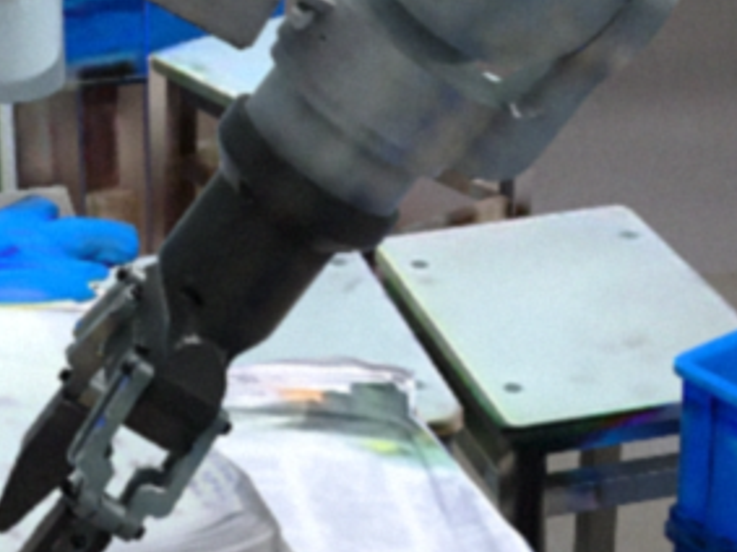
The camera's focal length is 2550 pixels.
Relative to the camera, is the spot at pixel <173, 248> nearer than the spot at pixel <493, 381>? Format: JSON
=> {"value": true}
Estimate the true distance between the spot at pixel <509, 399> and the spot at pixel <493, 381>. Give it in cm. No need to be exact. Format: JSON
=> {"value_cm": 3}
How much farther than the spot at pixel <665, 1> is the spot at pixel <509, 399> from the camera? Give it in cm. No need to be exact. Format: JSON
=> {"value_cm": 109}
Camera distance of the spot at pixel <66, 334>? Give it in cm. No need to be exact. Format: JSON
=> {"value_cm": 131}
What's the depth to the spot at pixel <378, 186>? Give it in cm. No need to be exact. Format: JSON
=> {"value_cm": 84}
What's the range from the camera to the spot at pixel <240, 154>? Give it in cm. No need to be exact. Format: JSON
=> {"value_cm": 83}
